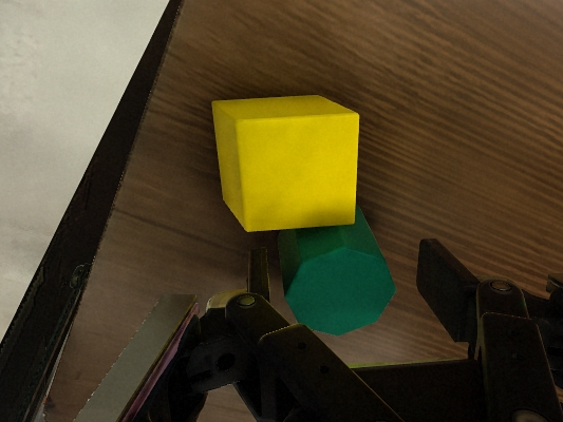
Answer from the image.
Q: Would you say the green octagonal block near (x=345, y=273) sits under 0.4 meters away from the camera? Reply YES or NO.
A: YES
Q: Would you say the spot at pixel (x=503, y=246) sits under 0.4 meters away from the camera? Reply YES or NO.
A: YES
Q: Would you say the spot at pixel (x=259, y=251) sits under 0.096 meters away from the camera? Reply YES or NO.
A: NO
